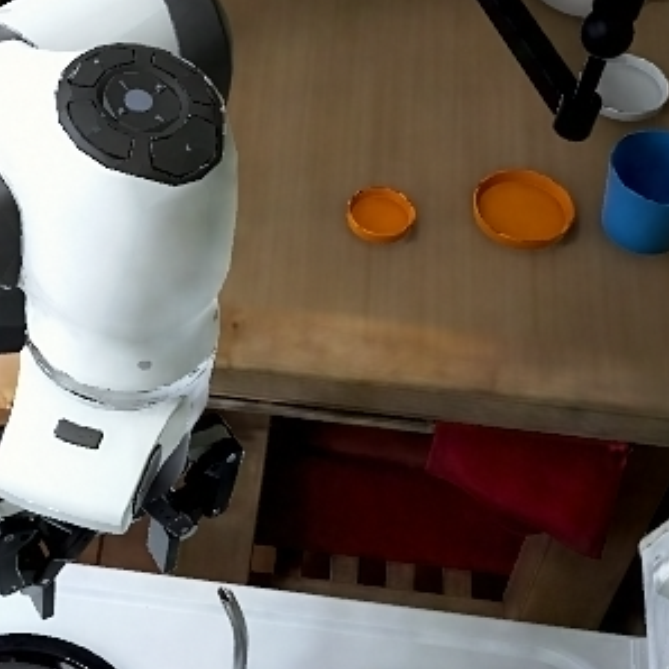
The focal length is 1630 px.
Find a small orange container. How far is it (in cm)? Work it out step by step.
Position in the image: (367, 209)
Endpoints: (347, 215), (414, 215)
Span in pixels = 414 - 347 = 67 px
Physical span ≈ 6.0 cm
Depth = focal length × physical span / span in pixels = 1630 × 6.0 / 67 = 146.0 cm
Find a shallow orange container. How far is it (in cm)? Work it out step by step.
Position in the image: (508, 218)
Endpoints: (473, 208), (574, 208)
Span in pixels = 574 - 473 = 101 px
Physical span ≈ 8.9 cm
Depth = focal length × physical span / span in pixels = 1630 × 8.9 / 101 = 143.6 cm
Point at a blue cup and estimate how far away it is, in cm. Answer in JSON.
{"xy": [652, 176], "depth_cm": 146.7}
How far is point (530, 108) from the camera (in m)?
1.560
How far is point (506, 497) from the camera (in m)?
1.435
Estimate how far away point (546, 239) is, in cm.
143.4
